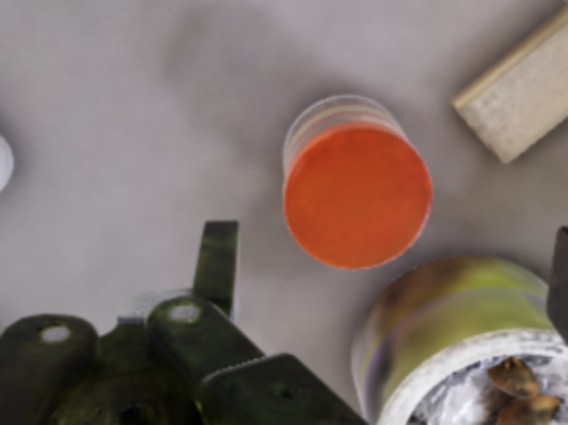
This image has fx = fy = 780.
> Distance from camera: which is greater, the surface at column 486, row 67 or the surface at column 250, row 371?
surface at column 486, row 67
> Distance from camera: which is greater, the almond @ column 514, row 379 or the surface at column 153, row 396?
almond @ column 514, row 379
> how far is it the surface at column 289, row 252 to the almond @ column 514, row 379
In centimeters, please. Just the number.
8.7
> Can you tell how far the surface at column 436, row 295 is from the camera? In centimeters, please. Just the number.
26.5
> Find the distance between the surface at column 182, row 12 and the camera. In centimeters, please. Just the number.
25.2
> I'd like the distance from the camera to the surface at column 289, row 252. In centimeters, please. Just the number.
28.5
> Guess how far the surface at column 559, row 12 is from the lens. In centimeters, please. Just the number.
25.6
